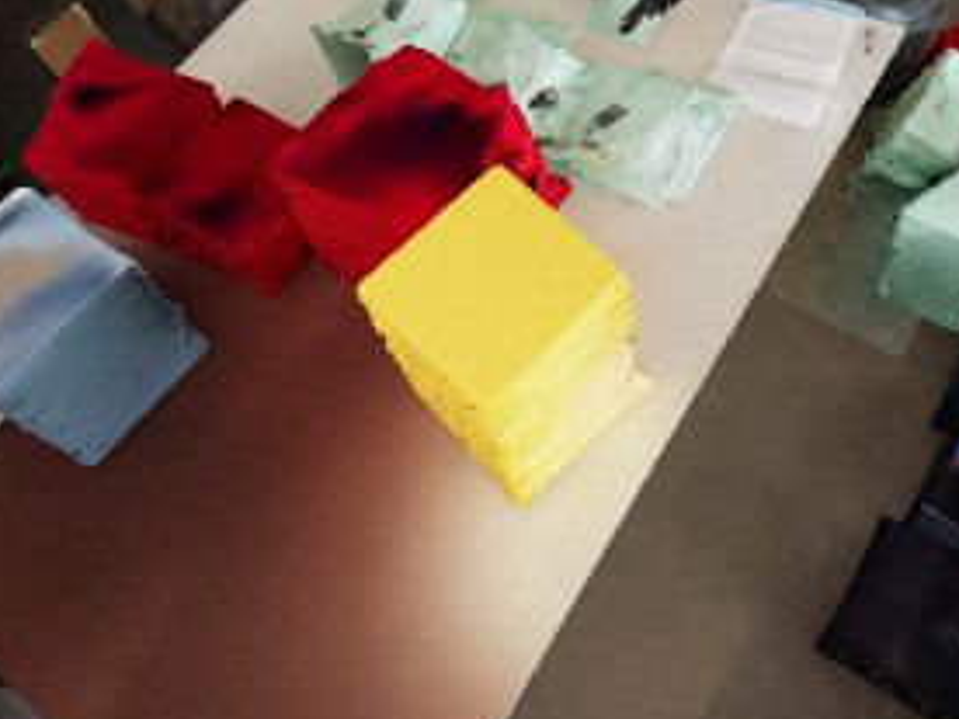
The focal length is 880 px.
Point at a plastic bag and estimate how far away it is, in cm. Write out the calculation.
Location: (780, 32)
Endpoints: (737, 24), (836, 70)
Apparent size = sqrt((836 - 737)^2 + (70 - 24)^2) = 109 px
Actual size: about 30.6 cm
Distance = focal length * actual size / apparent size = 880 * 30.6 / 109 = 247.0 cm
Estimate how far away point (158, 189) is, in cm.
208.9
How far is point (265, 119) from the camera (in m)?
2.16
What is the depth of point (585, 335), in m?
1.55
